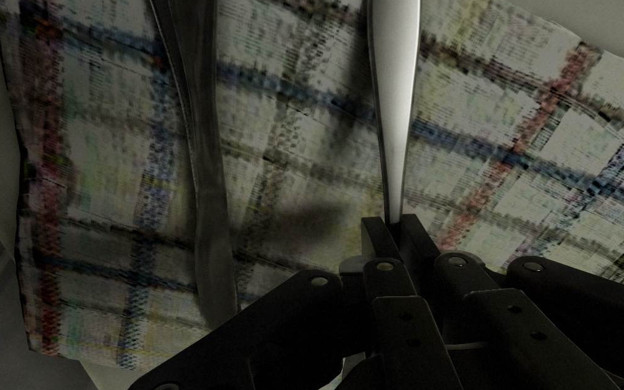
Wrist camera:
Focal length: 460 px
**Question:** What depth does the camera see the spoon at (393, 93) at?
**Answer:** 5.8 inches

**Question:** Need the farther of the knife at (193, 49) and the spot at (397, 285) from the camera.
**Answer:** the knife at (193, 49)

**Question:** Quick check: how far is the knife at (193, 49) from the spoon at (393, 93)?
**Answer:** 2.5 inches

